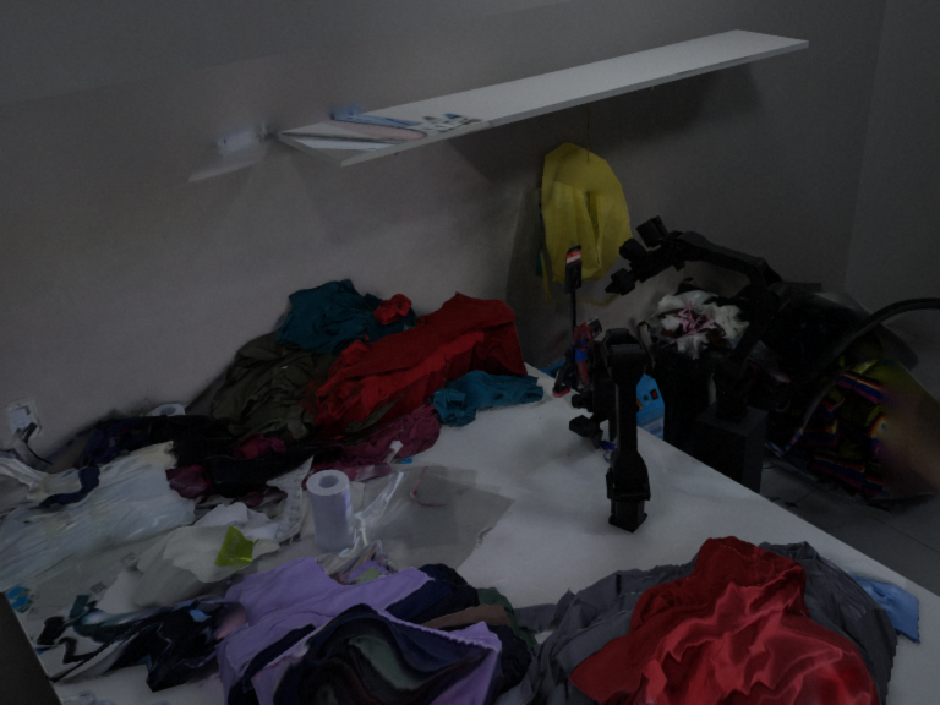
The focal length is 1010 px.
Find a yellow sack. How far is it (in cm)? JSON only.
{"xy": [588, 212], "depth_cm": 303.9}
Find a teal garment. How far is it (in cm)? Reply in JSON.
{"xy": [493, 389], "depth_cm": 267.3}
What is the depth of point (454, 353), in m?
2.66
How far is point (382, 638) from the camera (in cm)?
168.0
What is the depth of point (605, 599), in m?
1.91
